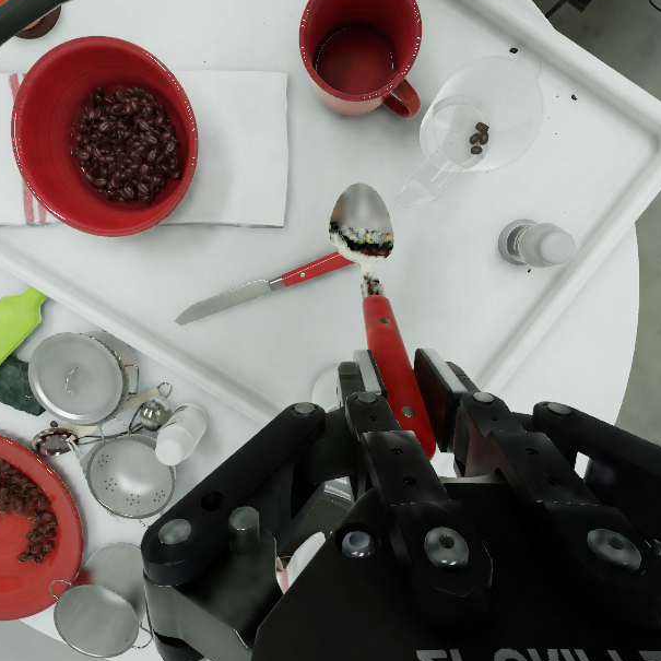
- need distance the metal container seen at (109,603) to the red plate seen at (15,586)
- 119 mm
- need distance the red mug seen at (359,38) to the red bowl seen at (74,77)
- 258 mm
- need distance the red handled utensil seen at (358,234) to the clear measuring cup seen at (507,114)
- 206 mm
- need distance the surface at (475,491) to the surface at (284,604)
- 46 mm
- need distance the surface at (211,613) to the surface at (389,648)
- 29 mm
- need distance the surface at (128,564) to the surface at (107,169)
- 435 mm
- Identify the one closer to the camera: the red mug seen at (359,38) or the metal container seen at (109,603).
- The red mug
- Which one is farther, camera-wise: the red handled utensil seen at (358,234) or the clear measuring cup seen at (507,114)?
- The clear measuring cup
